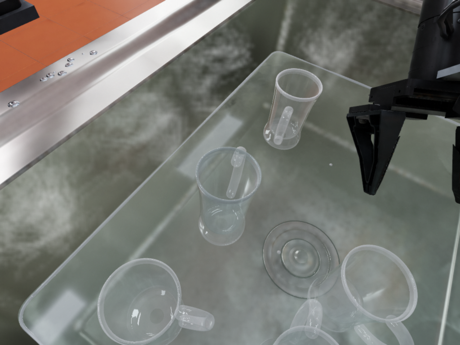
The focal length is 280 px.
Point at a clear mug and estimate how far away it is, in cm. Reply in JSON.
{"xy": [224, 154], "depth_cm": 34.4}
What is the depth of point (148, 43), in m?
0.270
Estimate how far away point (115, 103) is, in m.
0.226
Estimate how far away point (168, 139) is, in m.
0.328
